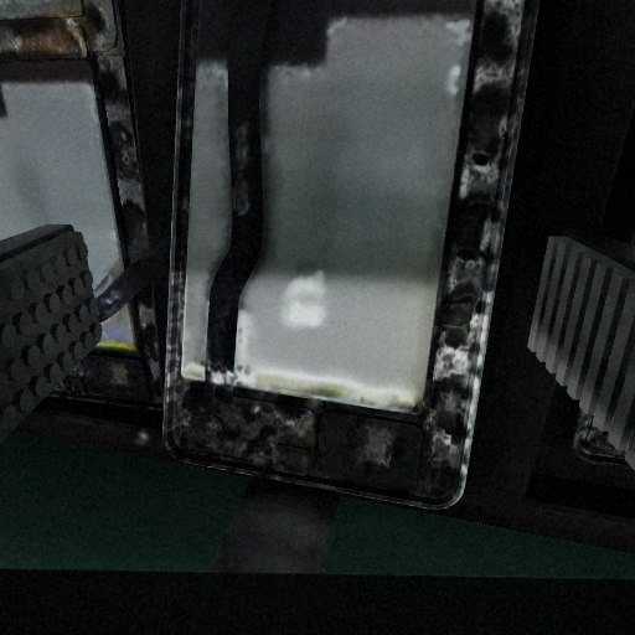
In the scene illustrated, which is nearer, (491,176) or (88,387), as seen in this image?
(491,176)

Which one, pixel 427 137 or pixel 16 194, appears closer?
pixel 427 137

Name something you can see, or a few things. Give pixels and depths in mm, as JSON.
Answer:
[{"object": "white rectangular phone component", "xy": [408, 261], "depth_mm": 106}]

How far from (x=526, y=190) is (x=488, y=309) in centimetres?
3.3

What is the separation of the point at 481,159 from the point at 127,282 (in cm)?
10.3

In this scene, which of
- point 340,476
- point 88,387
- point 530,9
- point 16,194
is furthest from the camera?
point 88,387

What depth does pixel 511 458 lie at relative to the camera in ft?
0.463

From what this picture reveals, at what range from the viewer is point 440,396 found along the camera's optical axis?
0.362 feet

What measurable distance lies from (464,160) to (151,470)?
177 mm

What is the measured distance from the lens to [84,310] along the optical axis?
3.40 inches

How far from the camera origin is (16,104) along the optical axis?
0.138 meters

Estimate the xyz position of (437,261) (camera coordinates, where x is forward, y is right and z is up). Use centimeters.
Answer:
(10.5, 2.6, 1.2)

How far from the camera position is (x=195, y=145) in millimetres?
112

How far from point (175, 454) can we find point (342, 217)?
0.073 m

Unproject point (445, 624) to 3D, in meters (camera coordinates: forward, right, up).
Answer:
(0.020, 0.005, -0.012)

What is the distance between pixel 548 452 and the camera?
15.3 centimetres

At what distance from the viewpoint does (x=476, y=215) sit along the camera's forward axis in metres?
0.103

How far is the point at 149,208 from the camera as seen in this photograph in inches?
5.33
